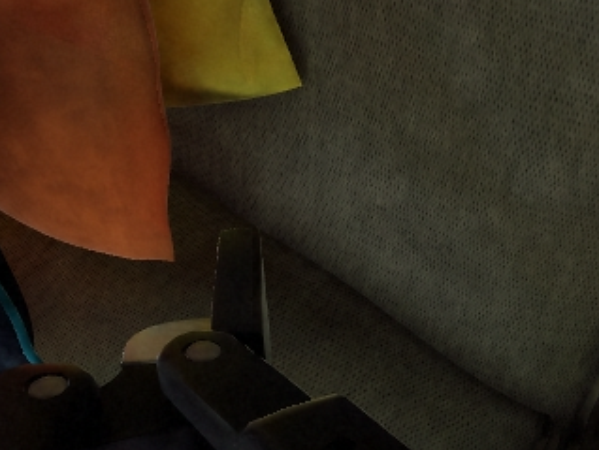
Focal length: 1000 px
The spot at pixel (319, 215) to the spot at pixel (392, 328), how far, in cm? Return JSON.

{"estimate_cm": 8.3}

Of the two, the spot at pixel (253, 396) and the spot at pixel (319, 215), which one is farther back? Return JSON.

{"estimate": "spot at pixel (319, 215)"}

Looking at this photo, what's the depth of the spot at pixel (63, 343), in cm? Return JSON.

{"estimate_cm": 61.6}

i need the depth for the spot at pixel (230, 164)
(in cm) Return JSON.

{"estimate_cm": 66.8}

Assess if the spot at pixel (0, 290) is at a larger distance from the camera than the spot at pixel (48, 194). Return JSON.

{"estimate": false}

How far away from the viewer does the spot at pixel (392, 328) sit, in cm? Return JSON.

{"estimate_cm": 60.9}

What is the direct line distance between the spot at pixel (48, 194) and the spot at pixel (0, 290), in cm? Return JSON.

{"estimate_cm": 21.1}

